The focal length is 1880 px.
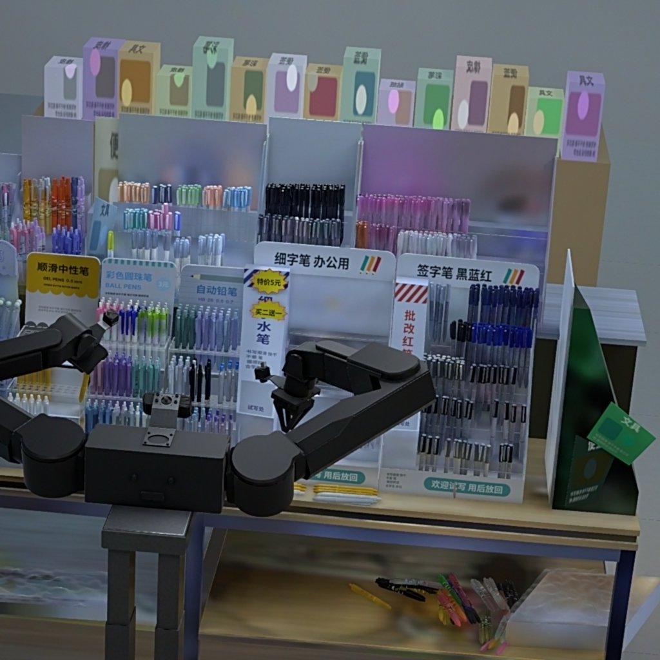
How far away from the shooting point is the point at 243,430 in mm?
4192

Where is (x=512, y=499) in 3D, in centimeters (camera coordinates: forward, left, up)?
(419.0, -40.5, -37.6)

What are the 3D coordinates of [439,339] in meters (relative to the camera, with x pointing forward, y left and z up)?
(4.227, -0.246, -0.022)

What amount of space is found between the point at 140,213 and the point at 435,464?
34.44 inches

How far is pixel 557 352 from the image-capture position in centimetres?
430.0

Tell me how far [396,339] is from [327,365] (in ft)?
1.086

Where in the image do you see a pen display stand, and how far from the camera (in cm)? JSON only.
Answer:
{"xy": [478, 441], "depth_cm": 423.7}

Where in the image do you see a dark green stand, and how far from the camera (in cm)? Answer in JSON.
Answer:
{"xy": [586, 483], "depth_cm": 414.2}

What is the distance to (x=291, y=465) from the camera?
11.542ft

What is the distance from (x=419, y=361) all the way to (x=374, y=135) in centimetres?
76.3

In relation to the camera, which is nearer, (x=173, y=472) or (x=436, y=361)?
(x=173, y=472)

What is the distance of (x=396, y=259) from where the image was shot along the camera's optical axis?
427.0 cm

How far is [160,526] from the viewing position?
11.415ft

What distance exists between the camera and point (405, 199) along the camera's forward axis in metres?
4.268

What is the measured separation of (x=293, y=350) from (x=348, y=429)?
37.7 cm

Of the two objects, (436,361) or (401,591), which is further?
(401,591)

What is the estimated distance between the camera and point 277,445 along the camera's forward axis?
11.649ft

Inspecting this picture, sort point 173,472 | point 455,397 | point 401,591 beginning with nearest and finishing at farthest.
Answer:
point 173,472, point 455,397, point 401,591

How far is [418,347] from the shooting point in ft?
13.688
